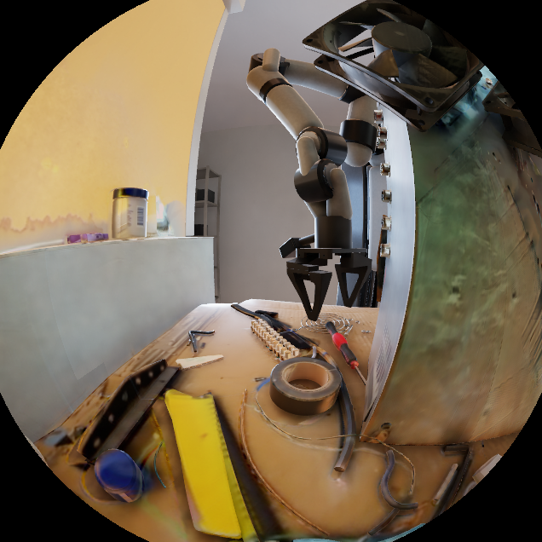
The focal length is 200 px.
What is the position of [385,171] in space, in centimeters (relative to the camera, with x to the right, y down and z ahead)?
(10.3, -8.9, 14.9)

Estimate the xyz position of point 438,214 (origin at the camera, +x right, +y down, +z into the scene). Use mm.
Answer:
(79, -27, 72)

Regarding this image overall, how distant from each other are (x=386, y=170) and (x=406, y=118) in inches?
3.56

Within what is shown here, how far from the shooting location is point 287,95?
0.250 meters

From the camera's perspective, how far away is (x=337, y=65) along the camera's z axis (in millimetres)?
72

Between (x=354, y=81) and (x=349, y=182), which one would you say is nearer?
(x=354, y=81)

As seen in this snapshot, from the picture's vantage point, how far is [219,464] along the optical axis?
80mm

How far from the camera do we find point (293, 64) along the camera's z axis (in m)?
0.284

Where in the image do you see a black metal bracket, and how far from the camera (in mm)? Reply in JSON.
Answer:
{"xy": [116, 418], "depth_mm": 94}

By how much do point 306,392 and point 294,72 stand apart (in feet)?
1.829

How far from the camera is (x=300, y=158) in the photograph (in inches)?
9.77

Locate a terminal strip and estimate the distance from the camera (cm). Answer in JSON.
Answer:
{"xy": [262, 331], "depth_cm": 26.3}

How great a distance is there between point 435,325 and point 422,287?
0.87 inches

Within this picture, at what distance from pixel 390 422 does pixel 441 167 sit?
152 millimetres

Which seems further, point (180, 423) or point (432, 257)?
point (180, 423)

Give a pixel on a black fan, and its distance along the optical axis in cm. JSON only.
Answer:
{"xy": [412, 100], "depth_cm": 5.0}

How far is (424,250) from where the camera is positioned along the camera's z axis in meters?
0.077

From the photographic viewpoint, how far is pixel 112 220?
22.9 centimetres

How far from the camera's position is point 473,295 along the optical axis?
0.067 metres

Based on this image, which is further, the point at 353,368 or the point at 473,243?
the point at 353,368

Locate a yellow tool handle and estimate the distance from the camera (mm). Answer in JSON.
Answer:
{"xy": [189, 421], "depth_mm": 113}

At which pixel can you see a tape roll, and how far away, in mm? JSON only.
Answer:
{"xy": [293, 366], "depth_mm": 179}
